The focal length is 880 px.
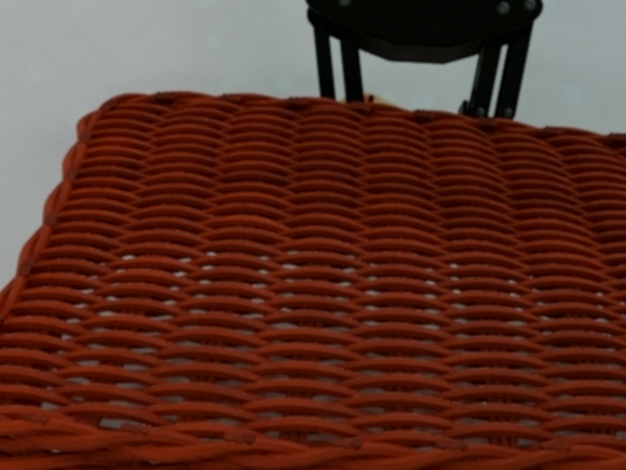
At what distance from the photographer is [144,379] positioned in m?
0.206

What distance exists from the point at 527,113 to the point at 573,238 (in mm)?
276

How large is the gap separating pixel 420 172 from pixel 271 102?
0.060 meters

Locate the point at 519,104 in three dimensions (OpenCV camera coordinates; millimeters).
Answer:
(122, -77, 516)

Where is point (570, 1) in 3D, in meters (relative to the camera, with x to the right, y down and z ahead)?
(0.183, -0.165, 0.621)

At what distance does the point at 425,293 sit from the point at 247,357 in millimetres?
52

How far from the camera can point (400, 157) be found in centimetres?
27.4

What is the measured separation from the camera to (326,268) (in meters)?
0.234

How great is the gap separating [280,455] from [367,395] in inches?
1.02

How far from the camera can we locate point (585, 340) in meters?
0.215

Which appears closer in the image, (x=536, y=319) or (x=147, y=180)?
(x=536, y=319)

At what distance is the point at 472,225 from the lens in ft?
0.821

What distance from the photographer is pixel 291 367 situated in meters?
0.207

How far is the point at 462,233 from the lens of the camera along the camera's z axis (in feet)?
0.809

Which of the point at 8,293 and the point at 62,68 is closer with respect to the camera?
the point at 8,293

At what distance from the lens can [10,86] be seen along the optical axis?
513mm

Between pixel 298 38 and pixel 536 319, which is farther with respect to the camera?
pixel 298 38
